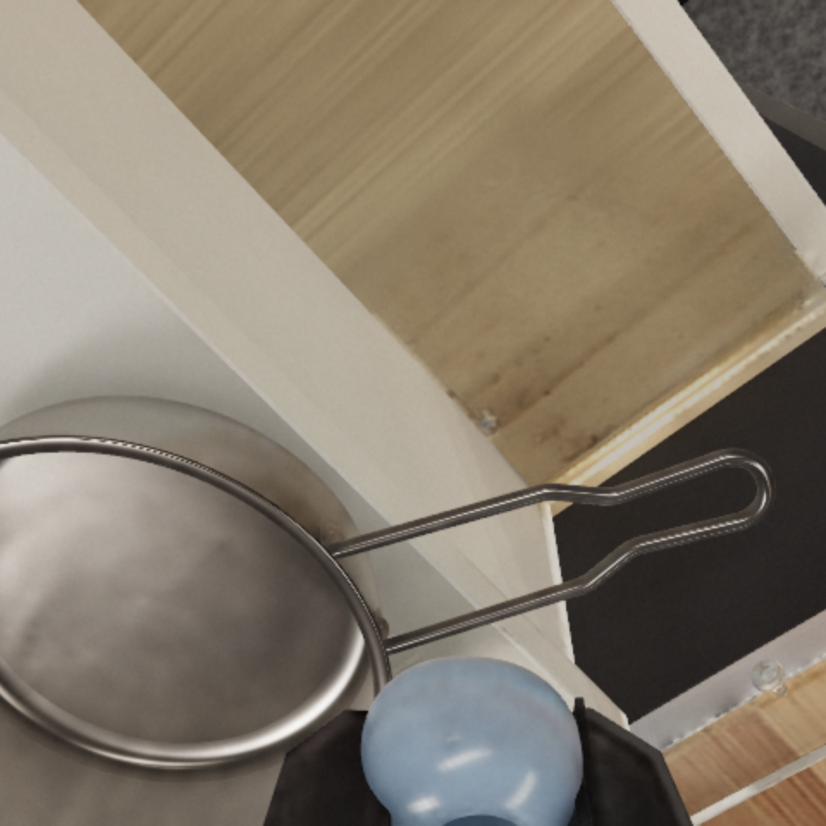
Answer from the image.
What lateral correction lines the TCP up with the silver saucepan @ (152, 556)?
5.7cm to the left.

